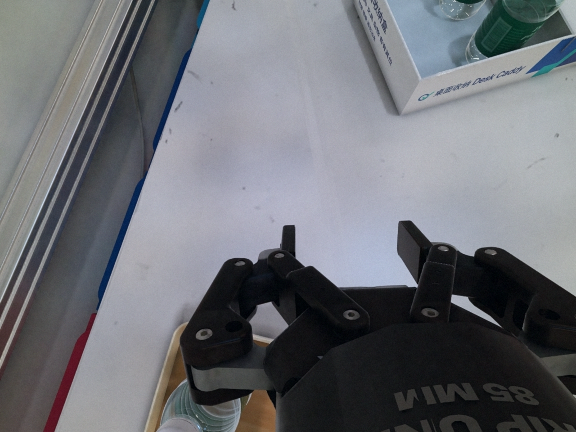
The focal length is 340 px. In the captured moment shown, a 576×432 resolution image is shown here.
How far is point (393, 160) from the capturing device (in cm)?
45.9

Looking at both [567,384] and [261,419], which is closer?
[567,384]

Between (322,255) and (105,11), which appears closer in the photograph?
(322,255)

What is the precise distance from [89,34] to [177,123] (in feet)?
0.766

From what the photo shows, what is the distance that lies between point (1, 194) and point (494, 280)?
61.6cm

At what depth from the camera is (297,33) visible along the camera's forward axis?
50.8 cm

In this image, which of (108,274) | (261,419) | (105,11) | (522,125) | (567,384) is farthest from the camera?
(108,274)

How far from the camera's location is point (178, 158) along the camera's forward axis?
18.52 inches

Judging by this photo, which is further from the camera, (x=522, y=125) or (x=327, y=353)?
(x=522, y=125)

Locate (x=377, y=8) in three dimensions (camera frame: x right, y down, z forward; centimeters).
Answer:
(11.7, -27.1, 44.4)

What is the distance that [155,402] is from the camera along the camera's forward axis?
382mm

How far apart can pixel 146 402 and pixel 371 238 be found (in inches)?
13.31

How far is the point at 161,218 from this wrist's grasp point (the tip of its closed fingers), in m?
0.315

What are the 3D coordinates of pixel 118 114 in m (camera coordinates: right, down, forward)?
(-0.352, -0.209, 0.703)

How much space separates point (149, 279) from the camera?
1.428 ft

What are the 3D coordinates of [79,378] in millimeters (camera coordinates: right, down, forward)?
(-253, 197, 412)

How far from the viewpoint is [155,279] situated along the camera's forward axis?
435 millimetres

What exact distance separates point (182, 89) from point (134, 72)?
310 millimetres

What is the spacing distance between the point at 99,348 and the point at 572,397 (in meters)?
0.471

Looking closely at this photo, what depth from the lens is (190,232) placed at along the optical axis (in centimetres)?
44.7

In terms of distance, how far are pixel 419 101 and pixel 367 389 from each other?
0.451 metres

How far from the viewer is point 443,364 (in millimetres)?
67

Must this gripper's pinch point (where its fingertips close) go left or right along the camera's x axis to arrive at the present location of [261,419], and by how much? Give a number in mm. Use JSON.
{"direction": "left", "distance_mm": 66}

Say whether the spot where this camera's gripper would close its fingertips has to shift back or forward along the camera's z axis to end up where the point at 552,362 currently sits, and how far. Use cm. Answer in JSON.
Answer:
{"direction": "back", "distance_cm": 10.4}

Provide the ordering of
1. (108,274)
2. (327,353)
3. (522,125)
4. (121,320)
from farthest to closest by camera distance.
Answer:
(108,274), (522,125), (121,320), (327,353)

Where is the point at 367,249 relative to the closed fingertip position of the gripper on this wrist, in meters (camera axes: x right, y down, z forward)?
(0.066, 0.030, 0.221)

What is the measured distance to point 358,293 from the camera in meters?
0.134
